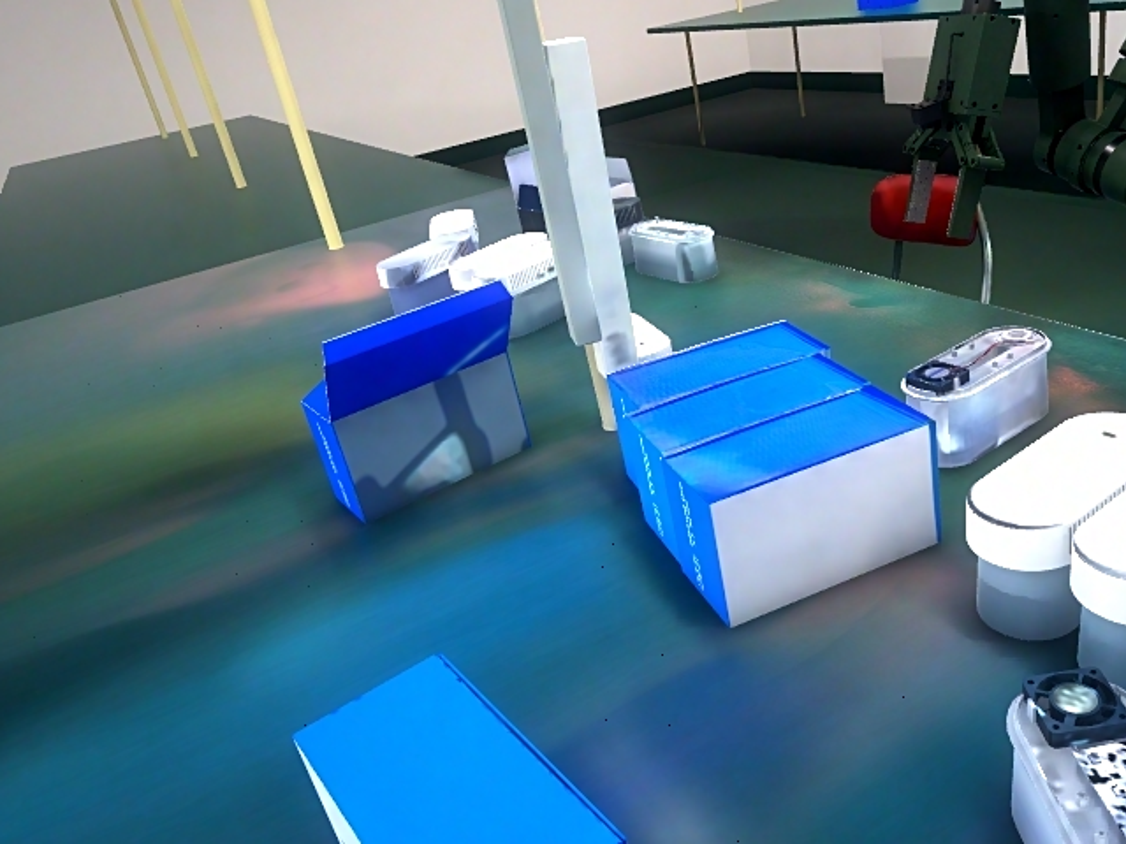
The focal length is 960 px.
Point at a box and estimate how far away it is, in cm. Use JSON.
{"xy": [440, 401], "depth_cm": 89.4}
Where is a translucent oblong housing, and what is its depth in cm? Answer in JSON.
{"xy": [984, 407], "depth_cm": 79.6}
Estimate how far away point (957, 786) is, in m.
0.514
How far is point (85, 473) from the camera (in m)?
1.093
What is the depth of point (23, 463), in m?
1.153
